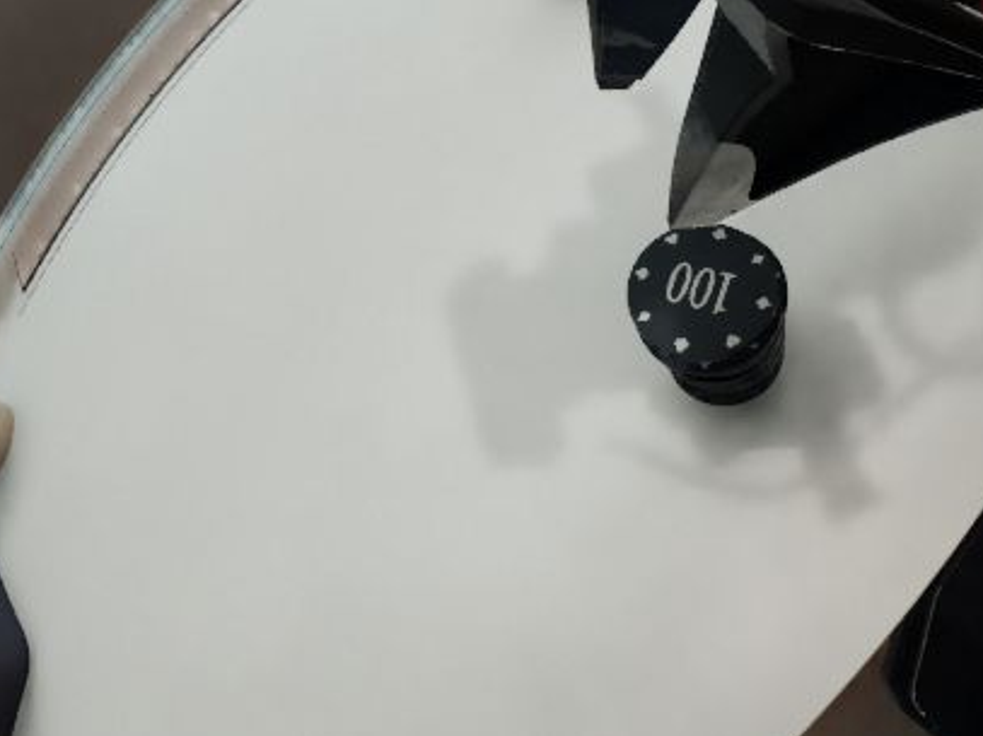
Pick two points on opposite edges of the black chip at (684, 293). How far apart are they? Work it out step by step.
Physical size ≈ 3.8 cm
Edges: (627, 293), (777, 293)
Size in pixels = 777 − 627 = 150 px
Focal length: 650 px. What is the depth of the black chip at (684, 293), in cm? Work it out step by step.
Distance from the camera = focal length × physical size ÷ size in pixels = 650 × 3.8 ÷ 150 = 16.5 cm
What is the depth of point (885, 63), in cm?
8.4
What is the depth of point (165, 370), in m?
0.296
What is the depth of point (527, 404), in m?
0.222
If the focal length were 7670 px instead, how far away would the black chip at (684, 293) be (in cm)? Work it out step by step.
Distance from the camera = focal length × physical size ÷ size in pixels = 7670 × 3.8 ÷ 150 = 194.3 cm
